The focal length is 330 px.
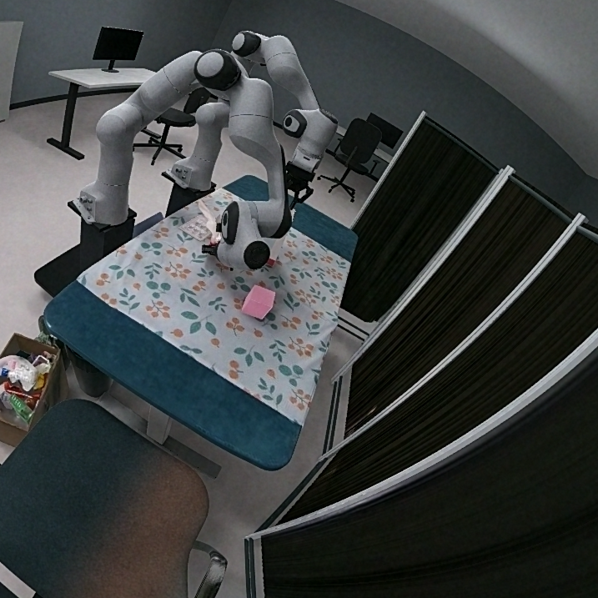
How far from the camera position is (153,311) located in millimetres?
790

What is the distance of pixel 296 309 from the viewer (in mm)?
1053

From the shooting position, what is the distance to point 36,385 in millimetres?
826

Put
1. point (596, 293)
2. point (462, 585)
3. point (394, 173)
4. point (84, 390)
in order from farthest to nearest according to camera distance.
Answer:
point (394, 173) > point (84, 390) > point (596, 293) > point (462, 585)

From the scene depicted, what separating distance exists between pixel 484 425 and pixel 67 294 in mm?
923

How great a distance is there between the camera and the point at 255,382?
78.3 centimetres

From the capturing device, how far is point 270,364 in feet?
2.776

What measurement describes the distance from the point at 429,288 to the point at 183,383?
3.441ft

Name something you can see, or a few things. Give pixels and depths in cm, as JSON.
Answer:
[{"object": "pink foam block", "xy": [265, 299], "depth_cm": 92.2}, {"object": "office chair", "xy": [86, 551], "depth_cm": 49.5}, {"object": "white bag", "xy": [27, 377], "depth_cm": 81.1}]

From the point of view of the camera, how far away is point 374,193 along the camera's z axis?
66.09 inches

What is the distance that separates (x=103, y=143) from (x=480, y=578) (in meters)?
1.183

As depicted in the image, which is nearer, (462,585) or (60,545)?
(462,585)

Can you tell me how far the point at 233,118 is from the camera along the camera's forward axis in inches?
27.18

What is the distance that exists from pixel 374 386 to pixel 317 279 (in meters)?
0.531

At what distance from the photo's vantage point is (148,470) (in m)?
0.737

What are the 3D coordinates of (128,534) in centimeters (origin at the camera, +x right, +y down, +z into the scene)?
(-42.3, 58.2, 58.4)

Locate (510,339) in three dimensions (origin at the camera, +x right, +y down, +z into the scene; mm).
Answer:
(448, 83, 587)

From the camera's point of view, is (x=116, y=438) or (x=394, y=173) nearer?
(x=116, y=438)
